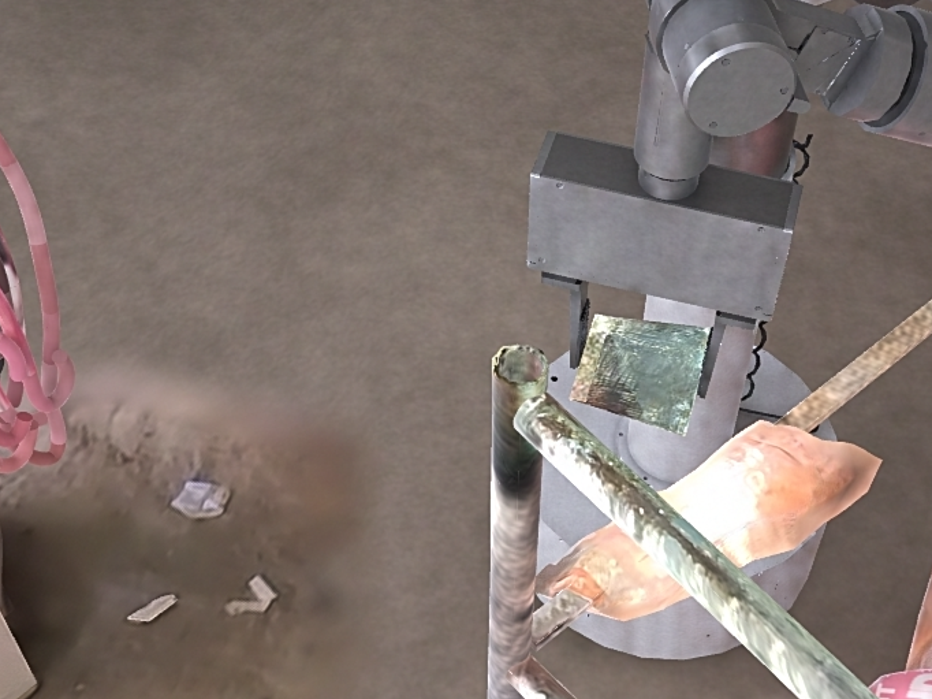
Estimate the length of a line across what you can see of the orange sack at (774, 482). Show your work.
Physical size ≈ 14.1 cm
Edges: (738, 433), (811, 533)
Apparent size = √((811 − 738)² + (533 − 433)²) = 124 px
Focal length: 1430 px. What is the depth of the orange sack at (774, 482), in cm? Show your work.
Depth = focal length × physical size ÷ apparent size = 1430 × 14.1 ÷ 124 = 162.6 cm
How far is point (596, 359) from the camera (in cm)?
103.1
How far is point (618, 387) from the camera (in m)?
1.018
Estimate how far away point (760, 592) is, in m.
1.026
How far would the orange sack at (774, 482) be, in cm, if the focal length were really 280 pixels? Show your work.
Depth = focal length × physical size ÷ apparent size = 280 × 14.1 ÷ 124 = 31.8 cm
